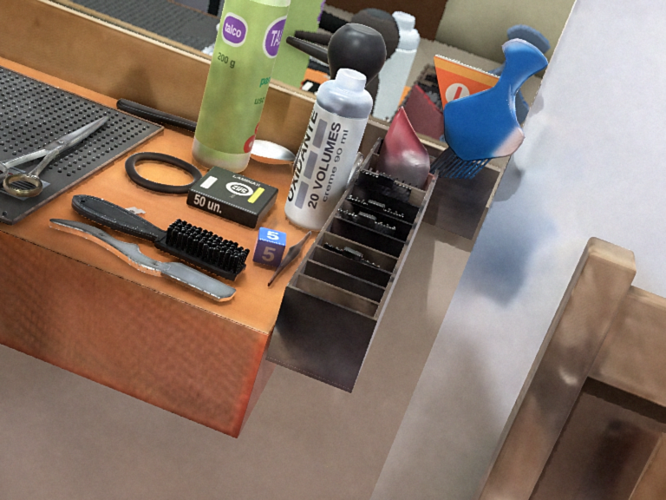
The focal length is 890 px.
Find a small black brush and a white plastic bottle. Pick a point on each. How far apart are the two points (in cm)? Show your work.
Small black brush: at (114, 217), depth ~ 65.7 cm
White plastic bottle: at (334, 158), depth ~ 71.4 cm
Difference across the image ~ 17.0 cm
Depth difference = 71.4 - 65.7 = 5.7 cm
Distance = sqrt(difference across the image**2 + depth difference**2) = sqrt(17.0**2 + 5.7**2) = 17.9 cm
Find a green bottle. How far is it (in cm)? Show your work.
Location: (234, 142)
Edge pixels: (208, 74), (267, 89)
Span in the image = sqrt((267 - 208)**2 + (89 - 74)**2) = 61 px
Physical span ~ 5.3 cm
Distance from the camera = focal length * physical span / span in the image = 890 * 5.3 / 61 = 77.3 cm
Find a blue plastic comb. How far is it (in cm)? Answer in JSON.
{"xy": [473, 134], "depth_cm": 78.0}
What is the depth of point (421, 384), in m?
0.955
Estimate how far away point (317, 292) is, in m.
0.599
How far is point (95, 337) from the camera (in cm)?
63.4
